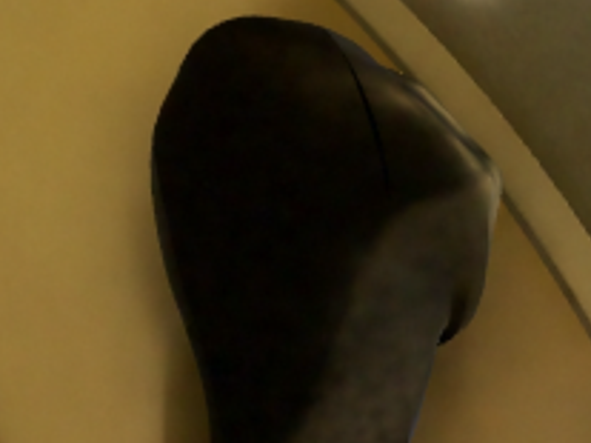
[request] Measure how much further back the spot at <101, 55> is relative to the spot at <212, 167>.
[reply] 5.8 cm
[request] Measure how much further back the spot at <115, 35> is relative to the spot at <369, 372>.
[reply] 7.0 cm
[request] Measure how much further back the spot at <529, 30> is relative to the spot at <24, 432>.
[reply] 13.2 cm
[request] What's the camera depth reading for the spot at <101, 281>?
[reply] 13.8 cm
[request] Tell me the distance between the spot at <101, 281> and the spot at <212, 167>.
[reply] 5.3 cm
[request] Please estimate how far the spot at <101, 55> lies from the spot at <529, 30>.
[reply] 20.2 cm
[request] How far is it from the spot at <369, 372> over to the spot at <115, 35>?
[reply] 13.4 cm
